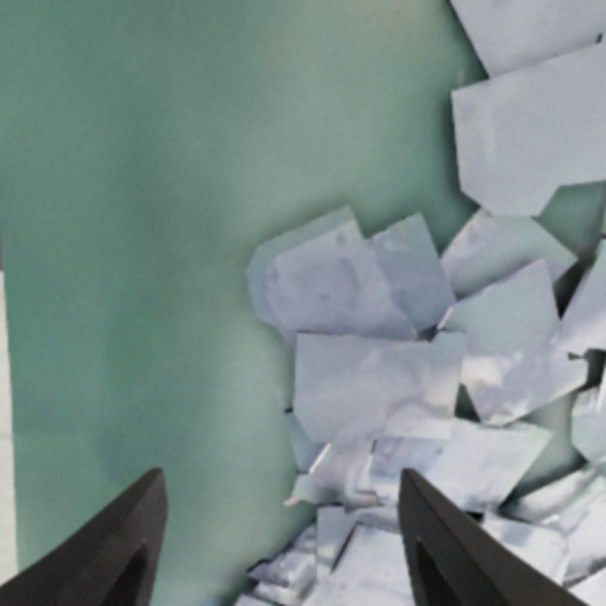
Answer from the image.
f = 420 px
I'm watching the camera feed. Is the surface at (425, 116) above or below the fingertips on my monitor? above
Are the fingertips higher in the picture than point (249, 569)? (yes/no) yes
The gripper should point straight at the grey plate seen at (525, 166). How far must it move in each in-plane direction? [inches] 2.6 right, then 2.9 up
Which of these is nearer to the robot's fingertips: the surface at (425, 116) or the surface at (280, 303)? surface at (280, 303)
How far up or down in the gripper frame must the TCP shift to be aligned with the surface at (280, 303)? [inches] 1.3 up
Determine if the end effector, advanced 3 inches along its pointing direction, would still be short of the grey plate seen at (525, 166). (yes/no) no
